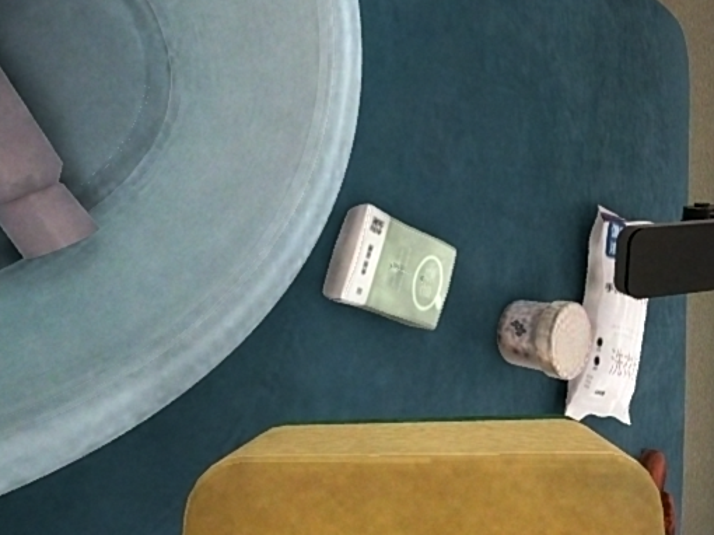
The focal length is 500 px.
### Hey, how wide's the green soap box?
5.2 centimetres

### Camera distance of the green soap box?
28.6 centimetres

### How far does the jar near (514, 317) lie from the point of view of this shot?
36.7 centimetres

